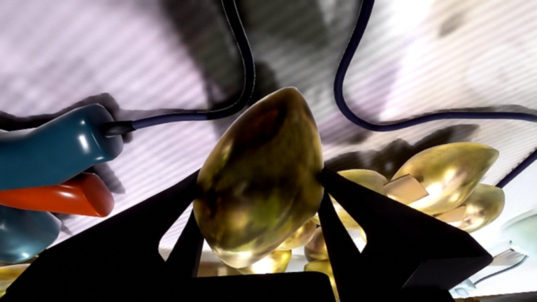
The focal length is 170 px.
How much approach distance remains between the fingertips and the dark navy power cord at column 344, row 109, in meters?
about 0.022 meters

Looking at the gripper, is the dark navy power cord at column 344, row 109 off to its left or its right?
right

